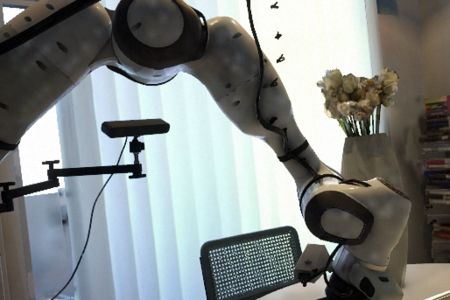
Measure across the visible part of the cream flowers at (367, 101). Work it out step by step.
True span ≈ 19.6 cm
Opposite edges: (324, 101), (393, 102)
Span in pixels = √((393 − 324)² + (102 − 101)²) = 69 px
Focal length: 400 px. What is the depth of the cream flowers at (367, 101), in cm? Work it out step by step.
Depth = focal length × true span ÷ span in pixels = 400 × 19.6 ÷ 69 = 113.6 cm
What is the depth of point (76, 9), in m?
0.375
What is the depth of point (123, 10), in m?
0.485
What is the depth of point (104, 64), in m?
0.576
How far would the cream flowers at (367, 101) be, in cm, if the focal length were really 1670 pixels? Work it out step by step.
Depth = focal length × true span ÷ span in pixels = 1670 × 19.6 ÷ 69 = 474.4 cm
